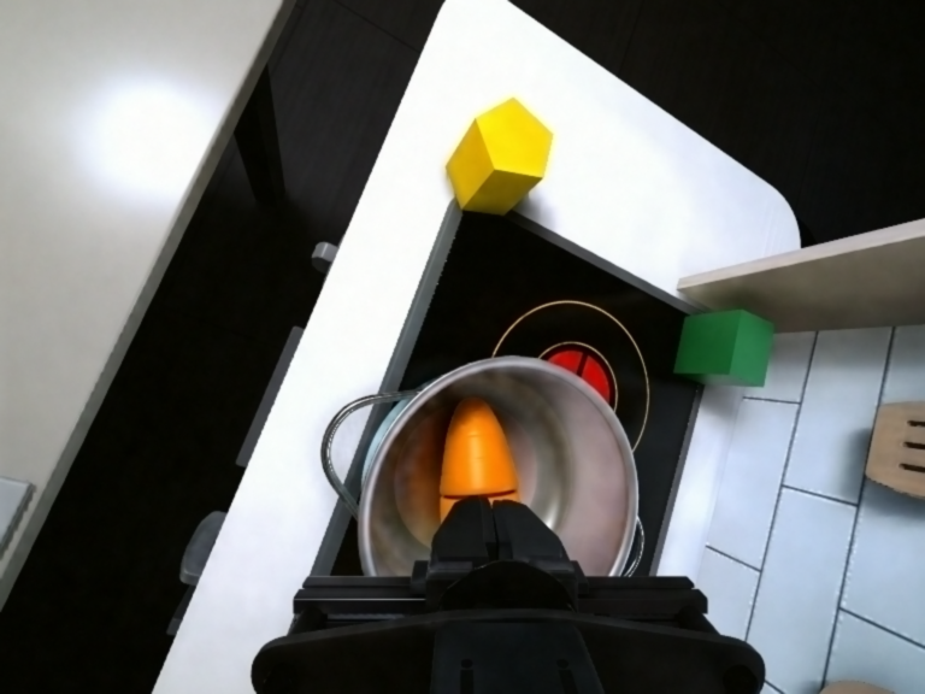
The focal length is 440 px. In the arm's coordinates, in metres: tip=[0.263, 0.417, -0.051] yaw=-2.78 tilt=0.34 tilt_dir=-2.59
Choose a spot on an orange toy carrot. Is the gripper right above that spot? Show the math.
Orange toy carrot: pixel (483, 475)
Going straight down, the gripper lands at: (452, 495)
Gap right in the picture ≈ 0.012 m
Gap up in the picture ≈ 0.009 m
Picture right, in the arm's axes = (cos(yaw), sin(yaw)) = (cos(-2.78), sin(-2.78)) = (-0.935, -0.354)
Picture up, in the arm's axes = (-sin(yaw), cos(yaw)) = (0.354, -0.935)
Move = gap right × picture right + gap up × picture up = 0.012 × (-0.935, -0.354) + 0.009 × (0.354, -0.935) = (-0.008, -0.013) m
New position = tip + move = (0.263, 0.417) + (-0.008, -0.013) = (0.255, 0.404) m
Length of the move = √((-0.008)² + (-0.013)²) = 0.015 m
Lined up (within 0.02 m)? 0.015 < 0.02, so yes
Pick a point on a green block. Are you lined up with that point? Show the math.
Green block: pixel (716, 335)
Going straight down, the gripper lands at: (452, 495)
Gap right in the picture ≈ 0.160 m
Gap up in the picture ≈ 0.074 m
Picture right, in the arm's axes = (cos(yaw), sin(yaw)) = (cos(-2.78), sin(-2.78)) = (-0.935, -0.354)
Picture up, in the arm's axes = (-sin(yaw), cos(yaw)) = (0.354, -0.935)
Move = gap right × picture right + gap up × picture up = 0.160 × (-0.935, -0.354) + 0.074 × (0.354, -0.935) = (-0.123, -0.126) m
New position = tip + move = (0.263, 0.417) + (-0.123, -0.126) = (0.140, 0.291) m
Length of the move = √((-0.123)² + (-0.126)²) = 0.176 m
Lined up (within 0.02 m)? 0.176 ≥ 0.02, so no
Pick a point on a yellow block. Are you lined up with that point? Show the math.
Yellow block: pixel (499, 160)
Going straight down, the gripper lands at: (452, 495)
Gap right in the picture ≈ 0.018 m
Gap up in the picture ≈ 0.146 m
Picture right, in the arm's axes = (cos(yaw), sin(yaw)) = (cos(-2.78), sin(-2.78)) = (-0.935, -0.354)
Picture up, in the arm's axes = (-sin(yaw), cos(yaw)) = (0.354, -0.935)
Move = gap right × picture right + gap up × picture up = 0.018 × (-0.935, -0.354) + 0.146 × (0.354, -0.935) = (0.035, -0.143) m
New position = tip + move = (0.263, 0.417) + (0.035, -0.143) = (0.298, 0.274) m
Length of the move = √(0.035² + (-0.143)²) = 0.147 m
Lined up (within 0.02 m)? 0.147 ≥ 0.02, so no
